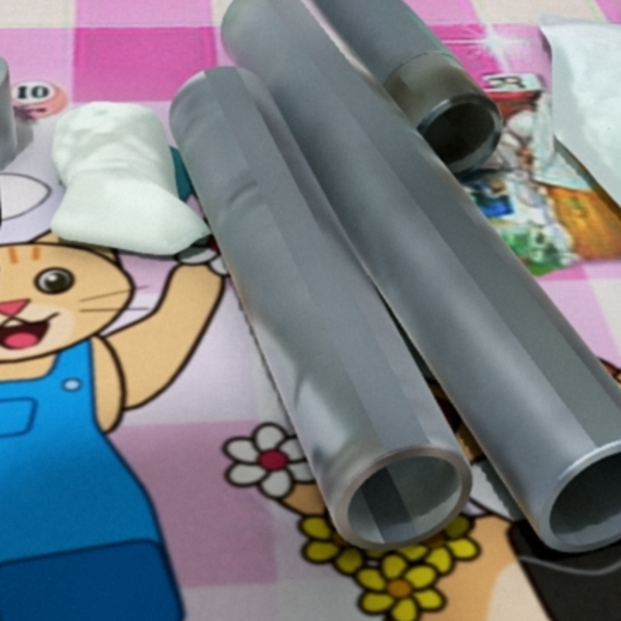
Tell me the distance from the viewpoint to the gray pipe @ (240, 168). In mm, please. Tell me briefly. Relative to the camera, the gray pipe @ (240, 168) sits at a depth of 307 millimeters.
Estimate the true distance between the surface at (175, 476) and the surface at (390, 345). In mm, please. Tell me briefly. The distance of the surface at (175, 476) from the surface at (390, 345) is about 49 millimeters.
Can you tell how far the surface at (535, 438) is from the camera? In mm, please. Tell me briefly. The distance from the camera to the surface at (535, 438) is 247 millimeters.
